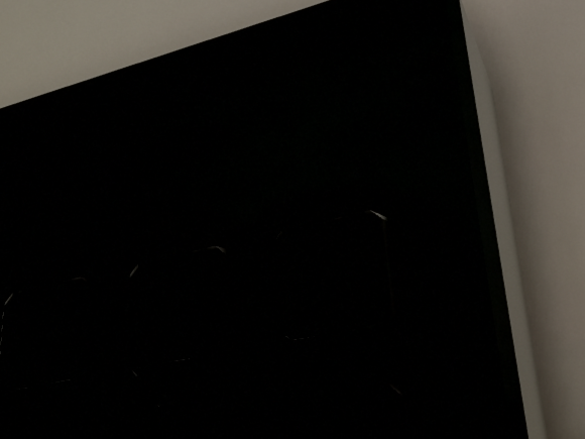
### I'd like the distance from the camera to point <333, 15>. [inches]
The distance between the lens and point <333, 15> is 4.4 inches.

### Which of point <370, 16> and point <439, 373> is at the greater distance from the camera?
Of point <370, 16> and point <439, 373>, the one farther from the camera is point <370, 16>.

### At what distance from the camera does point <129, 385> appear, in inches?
The distance between the camera and point <129, 385> comes out to 4.0 inches.

